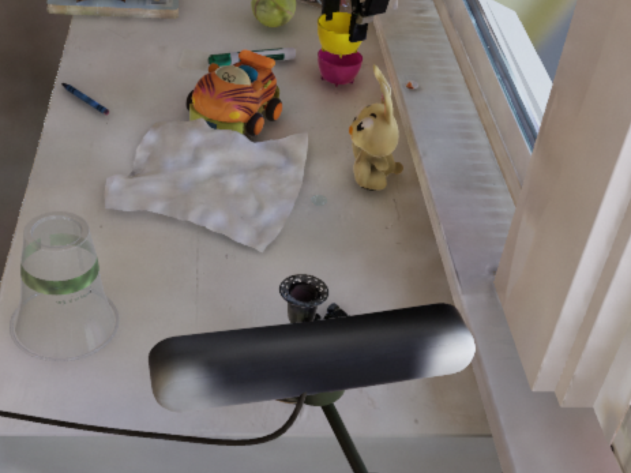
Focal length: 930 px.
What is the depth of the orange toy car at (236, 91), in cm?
112.2
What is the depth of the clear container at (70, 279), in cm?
81.6
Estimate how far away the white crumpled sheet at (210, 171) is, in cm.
107.0
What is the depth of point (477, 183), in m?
0.947
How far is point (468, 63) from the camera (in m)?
1.106
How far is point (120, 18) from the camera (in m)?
1.301
